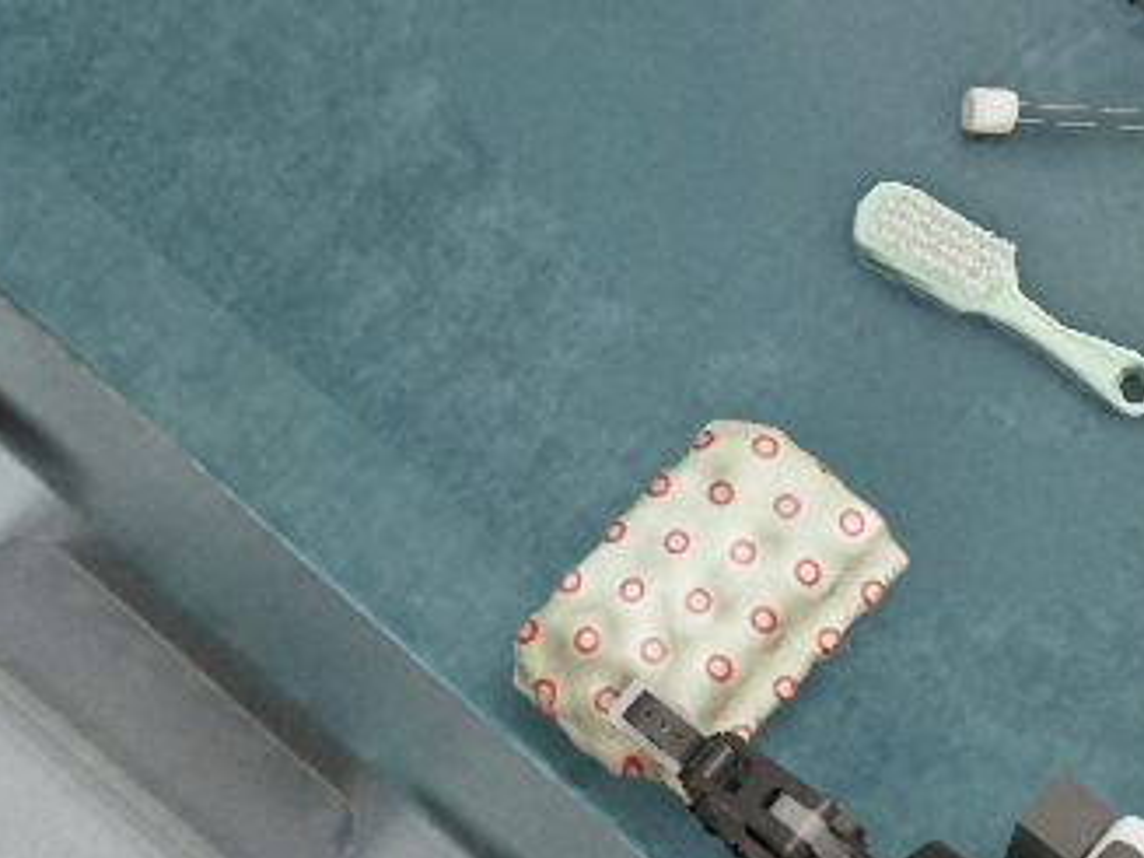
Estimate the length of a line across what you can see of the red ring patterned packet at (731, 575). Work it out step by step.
True span ~ 15.3 cm
Endpoints: (577, 748), (828, 469)
Span in the image = sqrt((828 - 577)**2 + (748 - 469)**2) = 375 px
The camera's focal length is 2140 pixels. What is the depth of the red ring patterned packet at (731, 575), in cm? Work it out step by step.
Depth = focal length * true span / span in the image = 2140 * 15.3 / 375 = 87.3 cm
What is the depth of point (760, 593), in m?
0.860
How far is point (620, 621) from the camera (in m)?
0.859
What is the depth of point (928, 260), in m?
0.955
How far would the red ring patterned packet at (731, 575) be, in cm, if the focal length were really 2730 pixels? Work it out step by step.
Depth = focal length * true span / span in the image = 2730 * 15.3 / 375 = 111.4 cm
